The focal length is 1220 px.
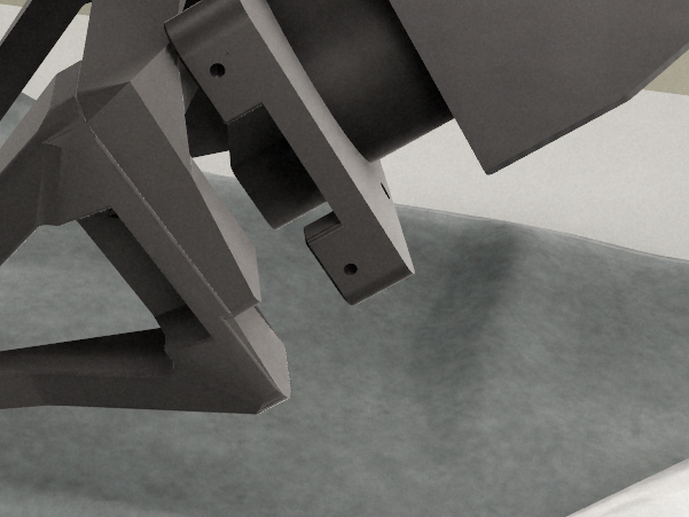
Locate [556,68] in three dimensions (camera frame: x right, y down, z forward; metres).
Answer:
(0.038, -0.034, 0.221)

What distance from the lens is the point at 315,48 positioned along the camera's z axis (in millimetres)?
225

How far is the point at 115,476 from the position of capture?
266mm

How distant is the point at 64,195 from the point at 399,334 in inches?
5.91

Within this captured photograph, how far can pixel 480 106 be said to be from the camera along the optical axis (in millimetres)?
223

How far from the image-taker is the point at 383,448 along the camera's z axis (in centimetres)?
28.6

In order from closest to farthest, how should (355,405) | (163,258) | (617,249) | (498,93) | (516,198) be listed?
(163,258) → (498,93) → (355,405) → (617,249) → (516,198)

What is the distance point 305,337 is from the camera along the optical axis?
0.322 m

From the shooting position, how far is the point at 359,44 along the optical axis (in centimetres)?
22.5

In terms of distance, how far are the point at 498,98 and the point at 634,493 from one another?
8.1 cm

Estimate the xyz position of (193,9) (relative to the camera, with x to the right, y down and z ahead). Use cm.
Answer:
(-2.4, -4.0, 19.8)

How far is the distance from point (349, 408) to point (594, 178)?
0.547 feet

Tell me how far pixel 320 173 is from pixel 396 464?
0.095 m

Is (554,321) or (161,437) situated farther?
(554,321)

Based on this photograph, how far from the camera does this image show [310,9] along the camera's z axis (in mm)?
224

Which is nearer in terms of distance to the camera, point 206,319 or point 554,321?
point 206,319

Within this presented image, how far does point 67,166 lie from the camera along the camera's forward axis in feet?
0.623

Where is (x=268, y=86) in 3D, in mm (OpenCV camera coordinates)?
(-12, -28, 202)

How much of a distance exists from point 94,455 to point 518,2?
0.136 meters

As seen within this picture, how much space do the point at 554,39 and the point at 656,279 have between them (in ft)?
0.524

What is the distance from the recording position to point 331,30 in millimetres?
224

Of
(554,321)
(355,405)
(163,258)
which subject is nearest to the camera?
(163,258)

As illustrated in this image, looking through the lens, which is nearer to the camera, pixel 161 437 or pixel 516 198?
pixel 161 437
